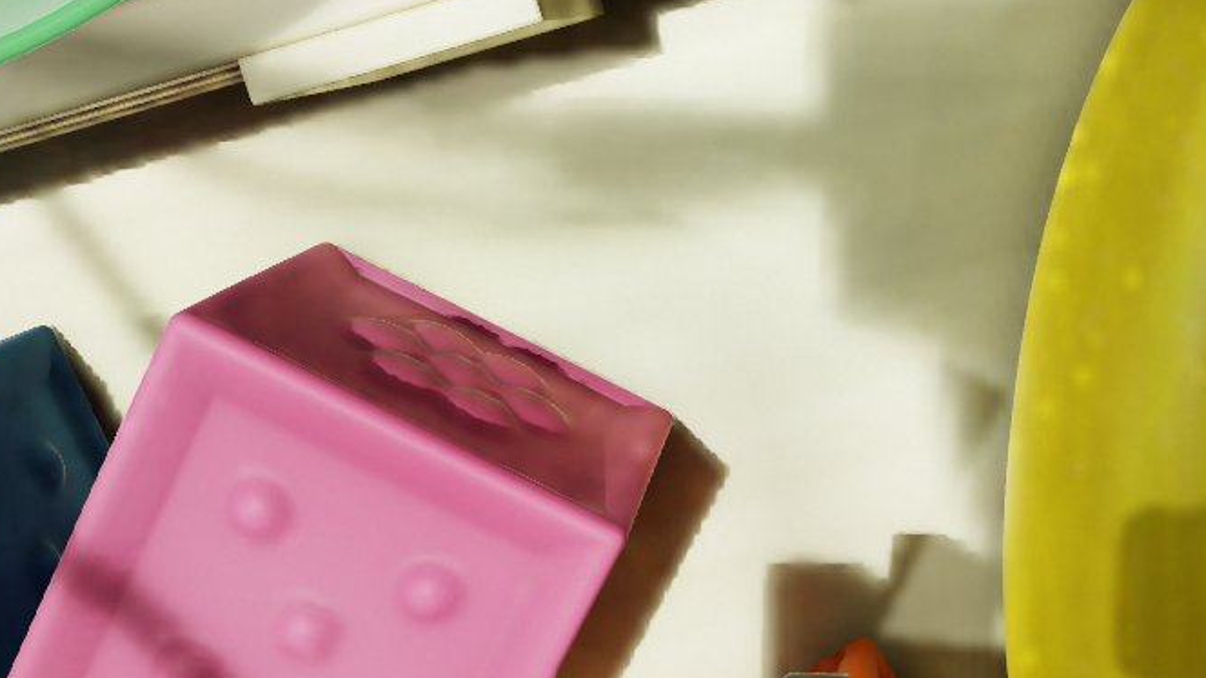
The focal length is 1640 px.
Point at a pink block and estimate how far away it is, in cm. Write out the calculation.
Location: (242, 537)
Edge pixels: (103, 465), (556, 674)
Size in the image = sqrt((556 - 103)^2 + (674 - 465)^2) = 499 px
True size: about 5.4 cm
Depth = focal length * true size / size in the image = 1640 * 5.4 / 499 = 17.7 cm
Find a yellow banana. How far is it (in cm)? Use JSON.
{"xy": [1137, 437], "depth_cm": 19.7}
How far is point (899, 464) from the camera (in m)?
0.230
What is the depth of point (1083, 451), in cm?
20.1
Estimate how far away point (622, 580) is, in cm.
23.3
